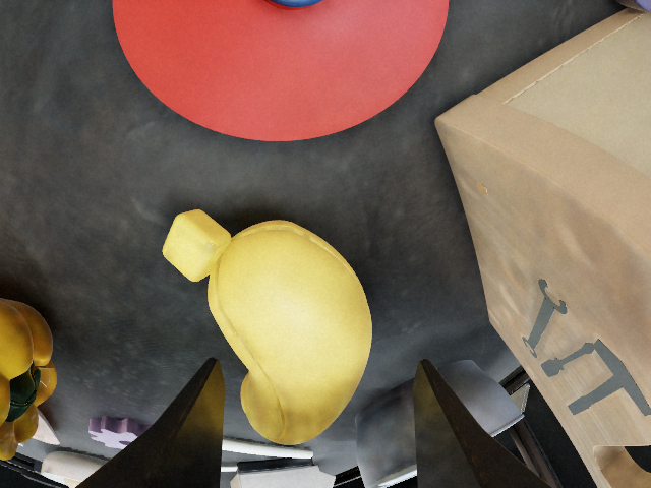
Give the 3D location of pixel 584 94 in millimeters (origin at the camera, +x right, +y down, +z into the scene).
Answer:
(56, -33, 39)

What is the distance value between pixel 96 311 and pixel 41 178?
0.045 m

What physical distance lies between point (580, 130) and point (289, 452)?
0.815ft

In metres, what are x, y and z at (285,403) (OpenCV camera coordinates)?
(-0.010, 0.038, 0.062)

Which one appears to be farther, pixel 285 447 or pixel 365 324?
pixel 285 447

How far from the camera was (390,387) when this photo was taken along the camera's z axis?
15.7 centimetres

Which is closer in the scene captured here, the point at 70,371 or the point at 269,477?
the point at 70,371

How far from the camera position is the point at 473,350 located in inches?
6.42

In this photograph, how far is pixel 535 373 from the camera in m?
0.096

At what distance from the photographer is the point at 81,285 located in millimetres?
62

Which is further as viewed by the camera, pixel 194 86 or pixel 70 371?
pixel 70 371

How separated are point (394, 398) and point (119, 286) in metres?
0.153

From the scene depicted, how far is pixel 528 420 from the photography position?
0.240m

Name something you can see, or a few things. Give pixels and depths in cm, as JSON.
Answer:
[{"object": "toy banana", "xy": [273, 264], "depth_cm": 4.6}, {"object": "white rod", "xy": [260, 447], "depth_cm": 16.6}, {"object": "black utensil", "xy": [272, 464], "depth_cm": 20.7}]

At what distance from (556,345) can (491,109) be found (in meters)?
0.066

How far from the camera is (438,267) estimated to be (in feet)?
0.318

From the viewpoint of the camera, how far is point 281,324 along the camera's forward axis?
4.6 cm

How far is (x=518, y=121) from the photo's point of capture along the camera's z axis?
44 millimetres
